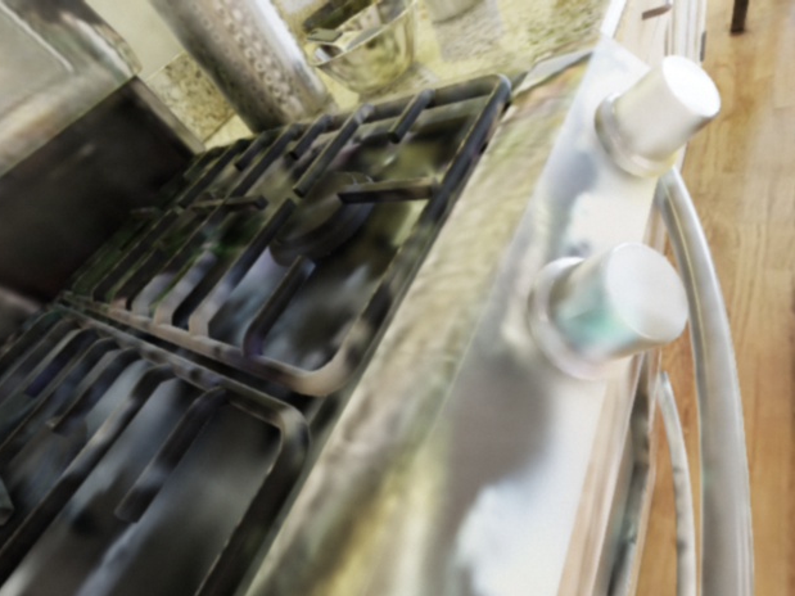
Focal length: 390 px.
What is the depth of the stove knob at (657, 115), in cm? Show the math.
True size ≈ 3.7 cm
Edges: (630, 87), (685, 143)
Size in the image = √((685 - 630)² + (143 - 87)²) = 78 px
Distance from the camera = focal length × true size / size in the image = 390 × 3.7 / 78 = 18.5 cm
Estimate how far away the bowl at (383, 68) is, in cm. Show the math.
True size ≈ 10.3 cm
Edges: (332, 78), (417, 15)
Size in the image = √((417 - 332)² + (78 - 15)²) = 106 px
Distance from the camera = focal length × true size / size in the image = 390 × 10.3 / 106 = 37.9 cm
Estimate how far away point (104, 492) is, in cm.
21.0
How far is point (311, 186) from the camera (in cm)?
27.8
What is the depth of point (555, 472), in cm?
13.8
